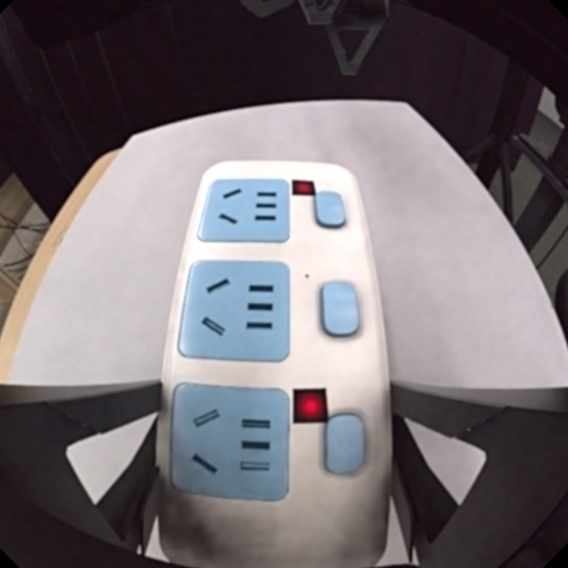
Input: the depth at the power strip at pixel [233, 420]?
Output: Estimated at 67 mm.
Input: how far past pixel [253, 346] is pixel [181, 49], depth-wise
Output: by 650 mm
Input: How far from the camera would you say pixel [183, 5] is?
Output: Looks like 559 mm.
Input: What's the depth to pixel [315, 325]?
Output: It's about 81 mm away.
Input: Estimate the distance from the camera to pixel [321, 415].
Output: Looks like 69 mm.
Input: distance camera pixel [301, 316]
Output: I'd say 82 mm.
